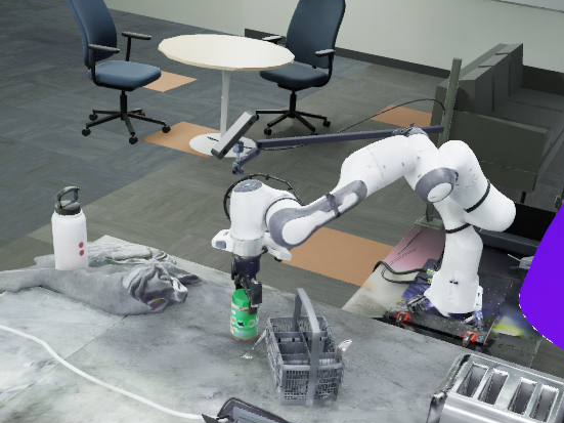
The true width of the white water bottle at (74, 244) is 0.09 m.
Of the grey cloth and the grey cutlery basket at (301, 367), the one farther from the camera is the grey cloth.
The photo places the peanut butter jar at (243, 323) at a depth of 2.10 m.
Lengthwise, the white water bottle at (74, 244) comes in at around 0.16 m.
